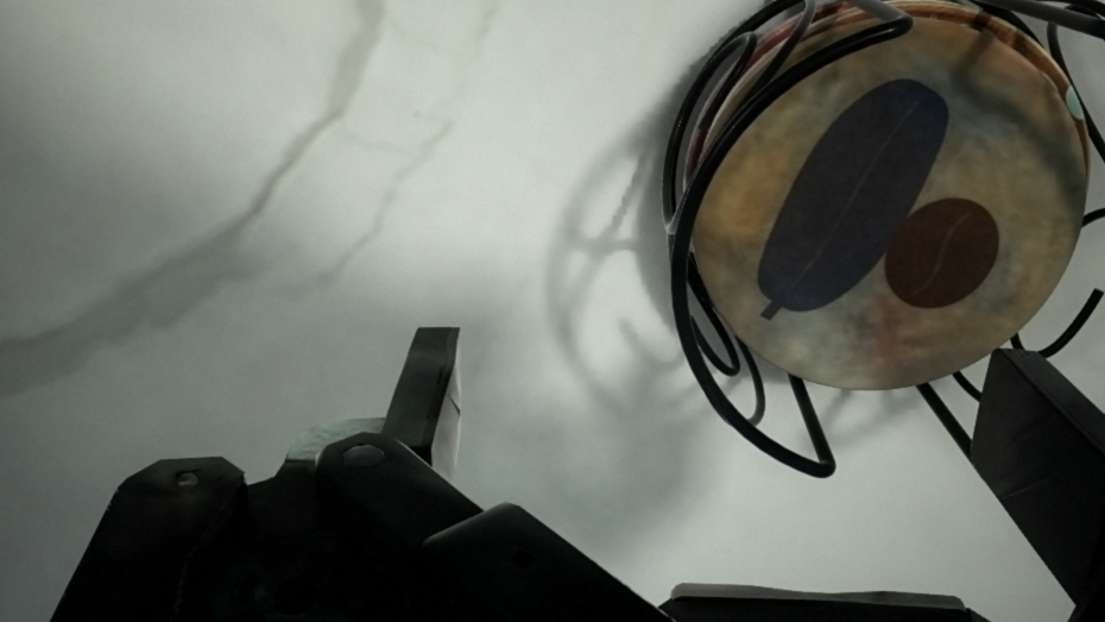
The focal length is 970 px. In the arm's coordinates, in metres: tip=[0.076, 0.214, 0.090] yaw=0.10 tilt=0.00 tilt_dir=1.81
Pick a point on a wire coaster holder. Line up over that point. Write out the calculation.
Wire coaster holder: at (1078, 19)
Where the gripper would land: (682, 275)
Error right in the image ≈ 0.078 m
Error up in the image ≈ 0.055 m
Image right, in the arm's axes = (cos(yaw), sin(yaw)) = (cos(0.10), sin(0.10)) = (0.995, 0.100)
Image up, in the arm's axes = (-sin(yaw), cos(yaw)) = (-0.100, 0.995)
Move = error right · image right + error up · image up = 0.078 · (0.995, 0.100) + 0.055 · (-0.100, 0.995) = (0.072, 0.063) m
Target = tip + move = (0.076, 0.214) + (0.072, 0.063) = (0.148, 0.277) m
Distance to move = √(0.072² + 0.063²) = 0.096 m
Lined up before the move (within 0.02 m)? 0.096 ≥ 0.02, so no
